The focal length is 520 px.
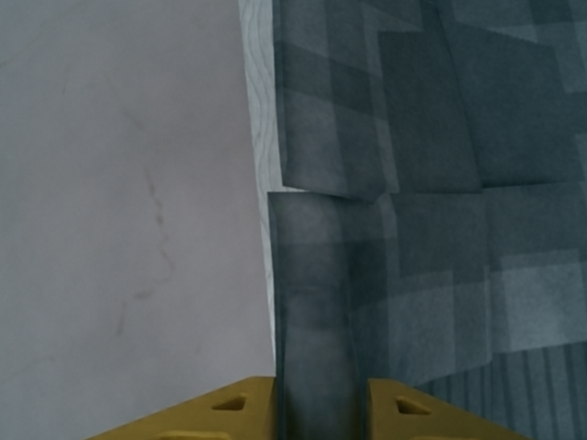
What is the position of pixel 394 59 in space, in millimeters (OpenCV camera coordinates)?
(30, -48, 155)

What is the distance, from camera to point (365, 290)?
0.111 meters

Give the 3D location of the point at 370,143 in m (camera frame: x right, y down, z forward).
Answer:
(0.020, -0.020, 0.134)

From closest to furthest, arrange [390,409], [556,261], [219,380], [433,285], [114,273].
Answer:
[390,409] < [433,285] < [556,261] < [219,380] < [114,273]

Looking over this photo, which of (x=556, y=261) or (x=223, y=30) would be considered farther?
(x=223, y=30)

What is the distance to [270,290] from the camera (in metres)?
0.232

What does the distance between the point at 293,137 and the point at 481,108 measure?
3.14 inches

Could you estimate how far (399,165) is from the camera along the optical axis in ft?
0.454

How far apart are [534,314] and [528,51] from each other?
0.087 meters

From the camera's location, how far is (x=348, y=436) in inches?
3.19

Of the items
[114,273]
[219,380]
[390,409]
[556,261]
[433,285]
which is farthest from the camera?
[114,273]

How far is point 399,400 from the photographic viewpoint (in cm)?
8.1

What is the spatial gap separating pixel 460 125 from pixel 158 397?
0.301 metres

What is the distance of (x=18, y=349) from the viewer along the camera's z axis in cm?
42.1

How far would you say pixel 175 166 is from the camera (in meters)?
0.370

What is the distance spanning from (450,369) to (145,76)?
0.321 meters

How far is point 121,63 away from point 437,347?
0.339 meters

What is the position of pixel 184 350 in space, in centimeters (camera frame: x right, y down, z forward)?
(-7.7, 9.2, 36.3)

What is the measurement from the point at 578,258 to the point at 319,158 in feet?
0.309

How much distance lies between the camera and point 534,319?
15.4 cm

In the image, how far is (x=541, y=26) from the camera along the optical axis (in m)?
0.175

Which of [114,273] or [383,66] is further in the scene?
[114,273]

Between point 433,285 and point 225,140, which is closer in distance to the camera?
point 433,285
